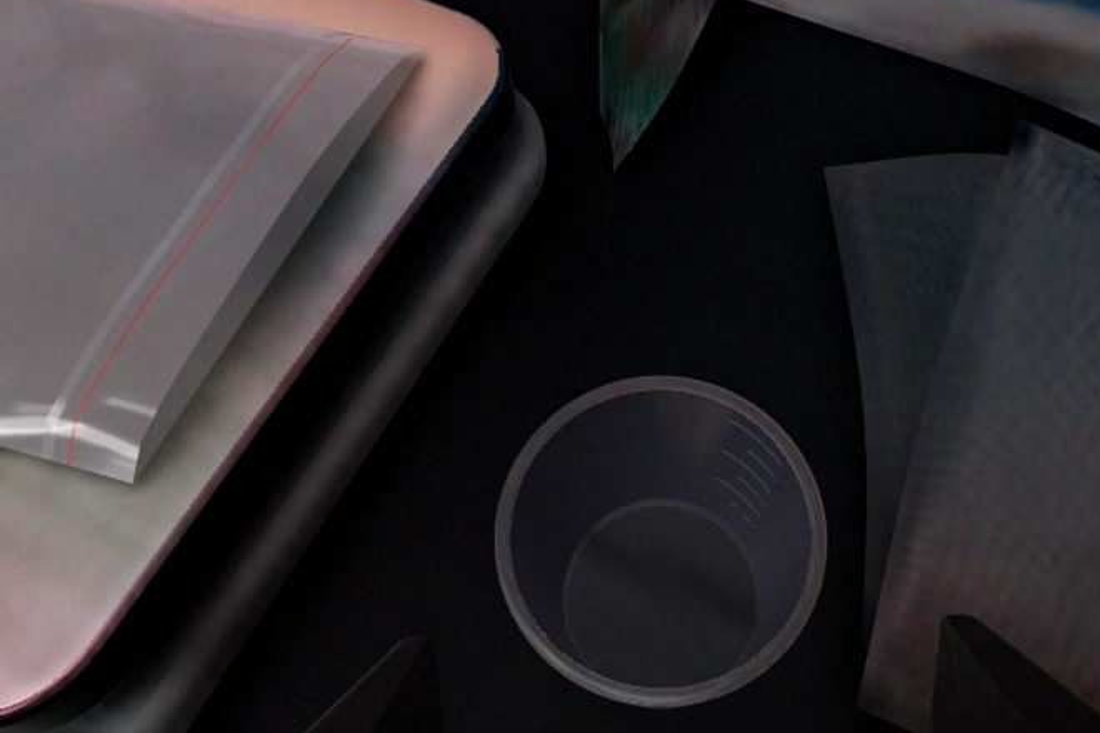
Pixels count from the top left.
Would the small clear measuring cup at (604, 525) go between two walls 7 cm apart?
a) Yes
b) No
a) Yes
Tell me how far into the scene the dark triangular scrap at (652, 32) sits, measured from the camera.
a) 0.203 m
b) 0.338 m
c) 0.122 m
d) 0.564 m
a) 0.203 m
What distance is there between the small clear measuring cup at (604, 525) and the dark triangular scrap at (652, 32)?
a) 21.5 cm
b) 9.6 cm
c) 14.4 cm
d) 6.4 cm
b) 9.6 cm
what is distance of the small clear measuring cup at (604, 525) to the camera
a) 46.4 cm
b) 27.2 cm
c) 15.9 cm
c) 15.9 cm
